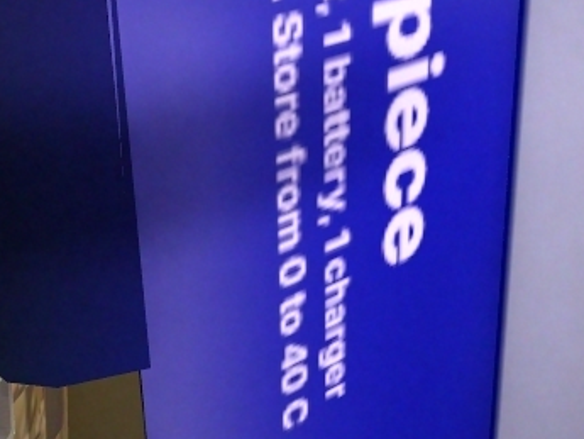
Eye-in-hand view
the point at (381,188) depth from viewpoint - 119 millimetres.
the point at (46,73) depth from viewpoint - 88 millimetres.
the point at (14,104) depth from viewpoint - 89 millimetres.
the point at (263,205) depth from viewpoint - 107 millimetres.
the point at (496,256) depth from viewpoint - 140 millimetres.
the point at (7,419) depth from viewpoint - 1120 millimetres.
